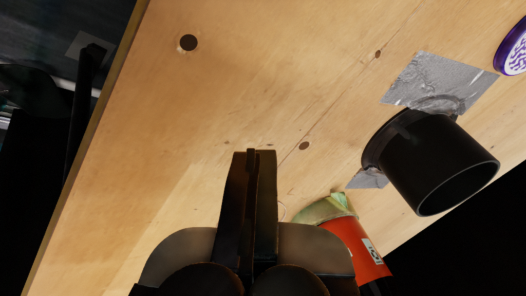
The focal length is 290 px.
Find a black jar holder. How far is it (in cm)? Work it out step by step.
Position in the image: (412, 139)
Edge pixels: (396, 188), (463, 129)
Size in the image = sqrt((463 - 396)^2 + (188 - 129)^2) = 89 px
Real size ≈ 7.6 cm
Depth = focal length * real size / size in the image = 290 * 7.6 / 89 = 24.8 cm
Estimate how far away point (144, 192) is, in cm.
22.4
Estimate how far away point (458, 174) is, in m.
0.292
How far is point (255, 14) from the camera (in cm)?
15.4
